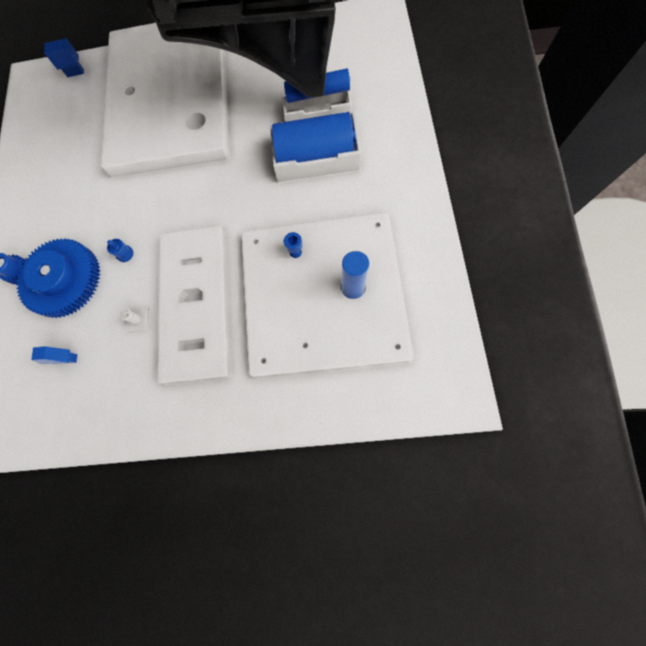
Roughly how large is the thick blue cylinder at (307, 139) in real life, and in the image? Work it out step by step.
Physical size: about 5.9 cm
Edge pixels: (273, 145), (354, 132)
Size in pixels = sqrt((354 - 273)^2 + (145 - 132)^2) = 82 px
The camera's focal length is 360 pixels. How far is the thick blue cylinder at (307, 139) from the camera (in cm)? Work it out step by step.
Distance = focal length * physical size / size in pixels = 360 * 5.9 / 82 = 25.9 cm
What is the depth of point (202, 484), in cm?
24.7
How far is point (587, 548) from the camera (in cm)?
21.3
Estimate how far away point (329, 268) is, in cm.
26.0
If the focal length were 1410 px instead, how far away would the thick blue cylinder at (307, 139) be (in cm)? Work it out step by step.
Distance = focal length * physical size / size in pixels = 1410 * 5.9 / 82 = 101.5 cm
